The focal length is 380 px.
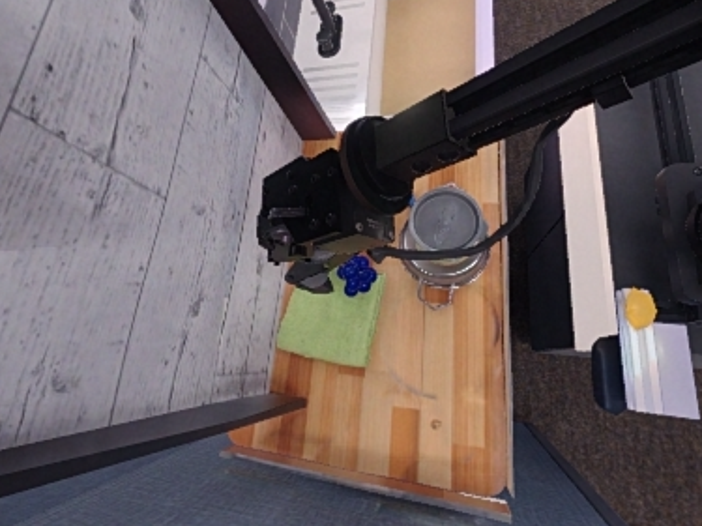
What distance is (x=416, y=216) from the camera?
0.364 meters

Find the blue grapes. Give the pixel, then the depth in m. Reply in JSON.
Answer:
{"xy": [354, 276], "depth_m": 0.406}

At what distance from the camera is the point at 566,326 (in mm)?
578

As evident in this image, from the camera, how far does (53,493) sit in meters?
0.373

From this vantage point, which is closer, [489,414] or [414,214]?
[414,214]

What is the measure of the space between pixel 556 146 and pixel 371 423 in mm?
506

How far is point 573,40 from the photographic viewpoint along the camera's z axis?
117 mm

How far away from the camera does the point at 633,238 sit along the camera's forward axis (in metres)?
0.437

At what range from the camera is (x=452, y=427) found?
0.396 m

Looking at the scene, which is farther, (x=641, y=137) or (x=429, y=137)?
(x=641, y=137)

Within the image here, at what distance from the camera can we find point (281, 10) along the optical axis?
496mm

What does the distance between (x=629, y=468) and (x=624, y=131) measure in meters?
0.670

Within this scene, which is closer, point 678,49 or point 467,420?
point 678,49

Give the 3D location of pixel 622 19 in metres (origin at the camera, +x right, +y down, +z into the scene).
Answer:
(0.079, -0.073, 0.112)

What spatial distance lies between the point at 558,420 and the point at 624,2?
2.940 feet

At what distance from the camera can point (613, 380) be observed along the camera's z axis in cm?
41.3

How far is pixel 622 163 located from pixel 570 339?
24.4 cm

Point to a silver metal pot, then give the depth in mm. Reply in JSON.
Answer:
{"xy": [438, 274], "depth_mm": 400}

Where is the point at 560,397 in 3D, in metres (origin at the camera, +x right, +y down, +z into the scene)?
(0.422, 0.269, 0.852)
